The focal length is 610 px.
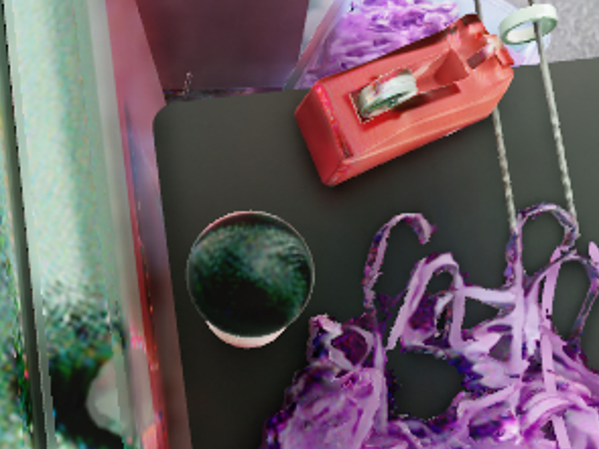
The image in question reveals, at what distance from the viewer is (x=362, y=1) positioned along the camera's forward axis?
3.236 ft

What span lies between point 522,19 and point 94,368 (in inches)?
17.07

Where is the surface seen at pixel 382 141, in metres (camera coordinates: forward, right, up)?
(0.430, 0.056, 0.056)

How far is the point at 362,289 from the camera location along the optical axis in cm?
47.2

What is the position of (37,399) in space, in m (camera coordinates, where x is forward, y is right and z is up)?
(0.292, -0.129, -0.086)

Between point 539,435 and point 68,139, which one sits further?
point 539,435

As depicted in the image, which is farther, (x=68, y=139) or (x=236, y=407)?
(x=236, y=407)

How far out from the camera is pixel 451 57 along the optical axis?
1.547 feet

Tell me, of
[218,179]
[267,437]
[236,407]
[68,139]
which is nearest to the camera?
[68,139]

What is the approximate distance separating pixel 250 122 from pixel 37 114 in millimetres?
209

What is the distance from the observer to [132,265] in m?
0.343

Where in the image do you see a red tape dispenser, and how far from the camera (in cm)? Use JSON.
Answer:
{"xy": [457, 102], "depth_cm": 45.2}

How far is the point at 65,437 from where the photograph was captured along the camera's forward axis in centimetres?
27.3

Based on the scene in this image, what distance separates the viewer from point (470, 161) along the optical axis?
1.646ft

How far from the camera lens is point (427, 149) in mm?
501

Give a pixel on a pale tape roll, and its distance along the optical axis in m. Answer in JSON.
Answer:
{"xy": [522, 15], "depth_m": 0.523}

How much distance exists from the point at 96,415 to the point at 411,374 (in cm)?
25.9

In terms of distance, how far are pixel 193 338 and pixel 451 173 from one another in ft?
0.787

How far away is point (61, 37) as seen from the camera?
0.314 metres
